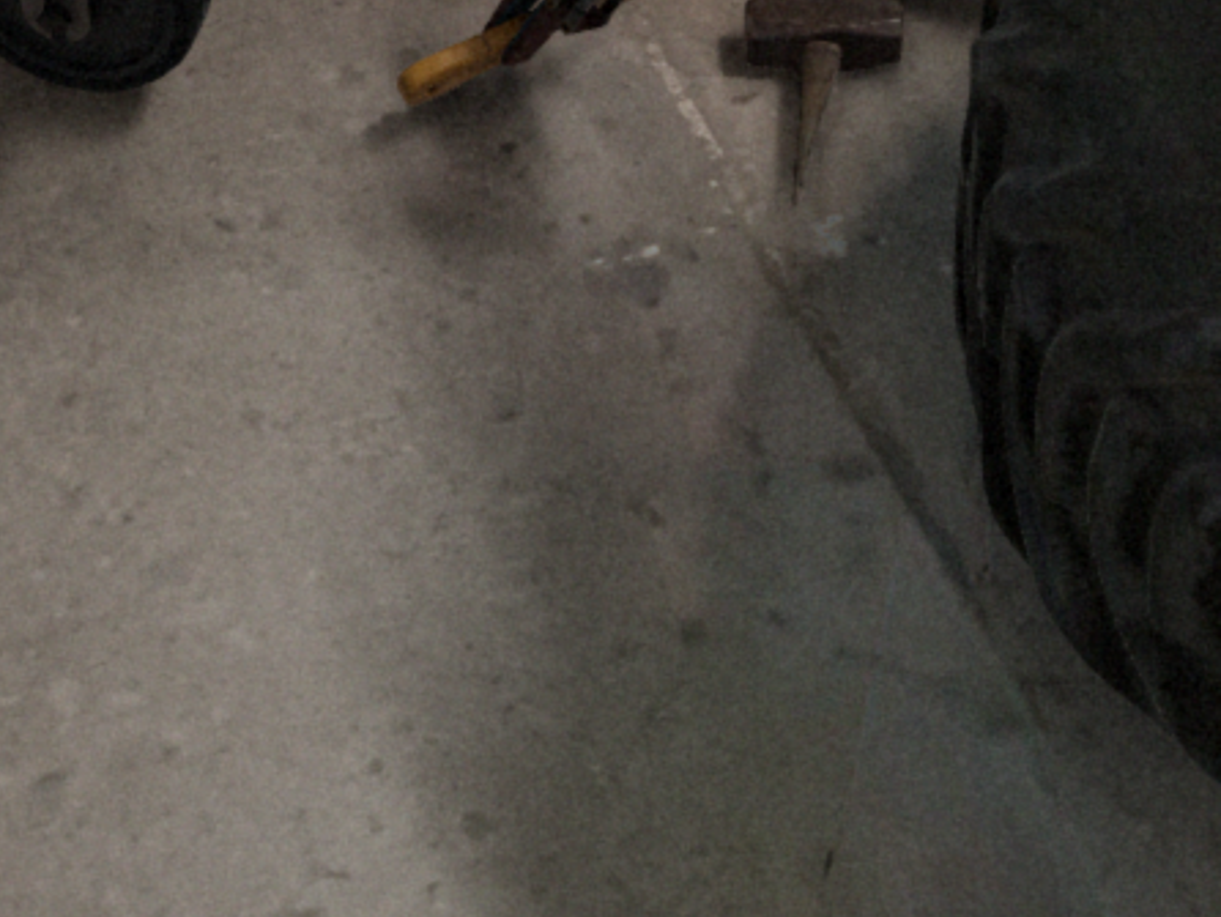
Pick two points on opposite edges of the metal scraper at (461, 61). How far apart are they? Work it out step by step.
Real size ≈ 8.1 cm
Edge pixels: (400, 92), (517, 34)
Size in pixels = √((517 - 400)² + (92 - 34)²) = 131 px
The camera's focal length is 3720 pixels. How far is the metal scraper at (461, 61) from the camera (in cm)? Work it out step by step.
Distance = focal length · real size / size in pixels = 3720 · 8.1 / 131 = 230.0 cm
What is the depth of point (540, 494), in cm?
211.4
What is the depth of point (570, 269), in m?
2.23
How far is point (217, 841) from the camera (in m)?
1.97
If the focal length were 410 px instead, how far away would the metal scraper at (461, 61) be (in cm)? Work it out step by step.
Distance = focal length · real size / size in pixels = 410 · 8.1 / 131 = 25.4 cm
